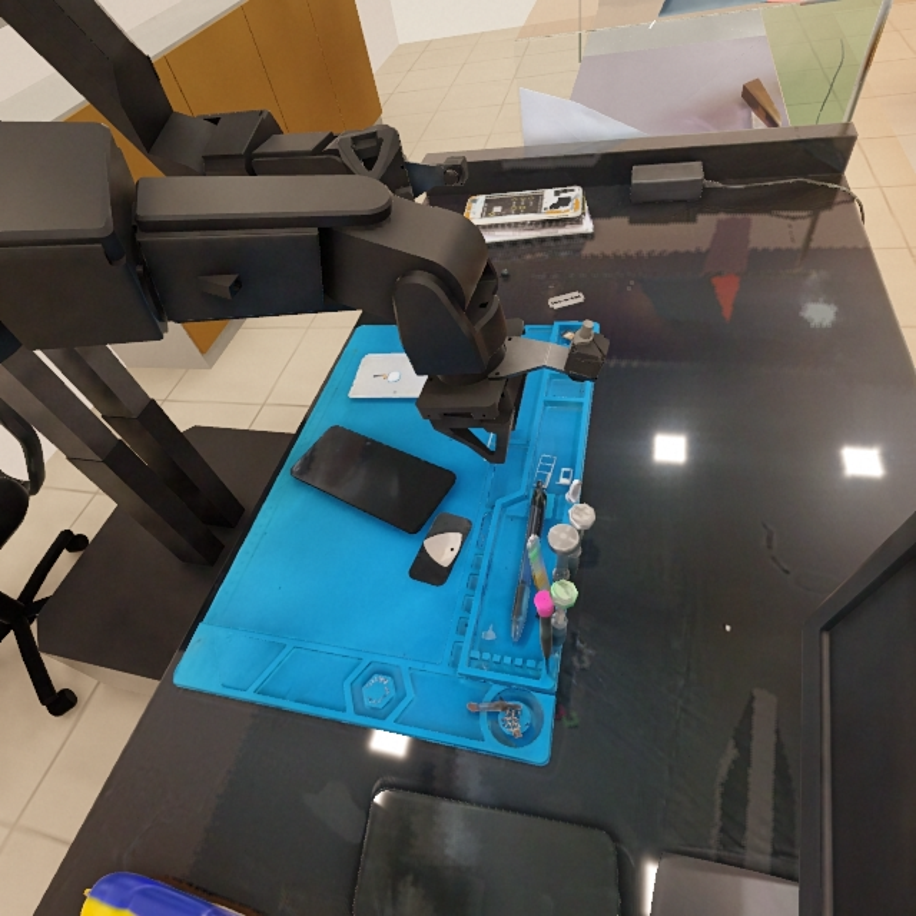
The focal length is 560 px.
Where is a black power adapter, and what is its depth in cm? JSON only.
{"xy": [669, 176], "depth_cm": 76.3}
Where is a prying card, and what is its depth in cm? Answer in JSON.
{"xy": [432, 574], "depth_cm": 46.8}
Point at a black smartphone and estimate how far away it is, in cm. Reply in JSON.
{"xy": [392, 481], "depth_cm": 53.1}
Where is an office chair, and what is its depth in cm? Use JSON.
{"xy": [10, 607], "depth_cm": 130.1}
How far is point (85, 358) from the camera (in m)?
0.850
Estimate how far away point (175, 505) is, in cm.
104.4
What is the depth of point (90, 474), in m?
0.940
